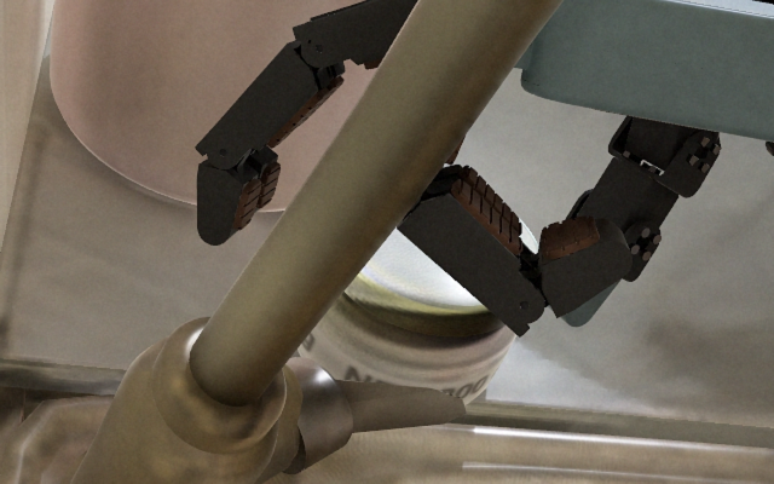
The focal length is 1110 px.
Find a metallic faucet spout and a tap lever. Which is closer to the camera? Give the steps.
Metallic faucet spout: at (416, 70), depth ≈ 21.8 cm
Tap lever: at (356, 408), depth ≈ 36.8 cm
Comparison: 21.8 < 36.8
Answer: metallic faucet spout
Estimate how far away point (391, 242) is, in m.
0.394
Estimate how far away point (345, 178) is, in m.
0.240
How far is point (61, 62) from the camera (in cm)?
46.2
